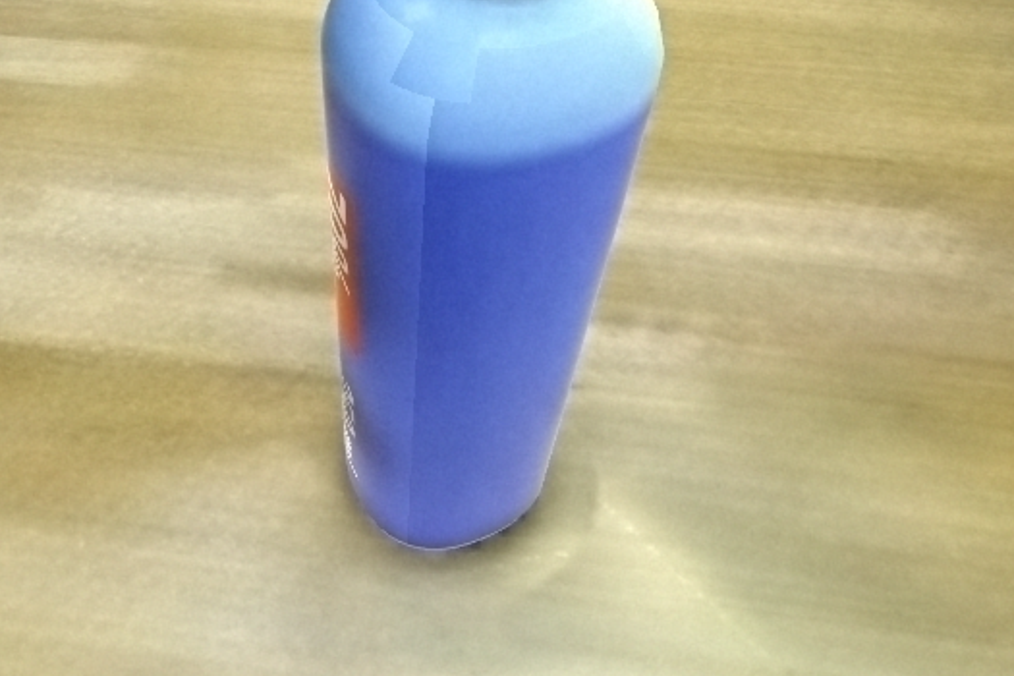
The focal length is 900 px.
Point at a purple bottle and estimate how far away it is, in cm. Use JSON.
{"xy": [464, 240], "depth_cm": 13.1}
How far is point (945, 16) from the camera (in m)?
0.359
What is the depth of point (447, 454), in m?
0.180
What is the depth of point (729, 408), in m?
0.244
